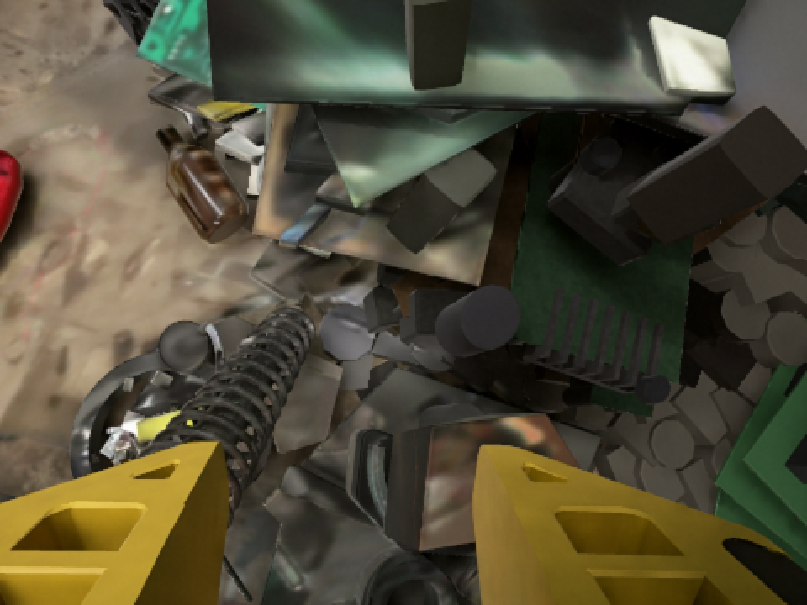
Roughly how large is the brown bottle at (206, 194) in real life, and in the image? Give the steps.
True span ≈ 6.3 cm
Opposite edges: (161, 126), (232, 233)
Span in pixels = √((232 − 161)² + (233 − 126)²) = 128 px
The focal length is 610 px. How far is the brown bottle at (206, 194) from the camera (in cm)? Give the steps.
Distance from the camera = focal length × true span / span in pixels = 610 × 6.3 / 128 = 30.0 cm
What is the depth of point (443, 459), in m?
0.212
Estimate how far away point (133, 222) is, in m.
0.316
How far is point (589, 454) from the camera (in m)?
0.323
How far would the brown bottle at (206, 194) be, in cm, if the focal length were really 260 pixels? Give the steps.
Distance from the camera = focal length × true span / span in pixels = 260 × 6.3 / 128 = 12.8 cm
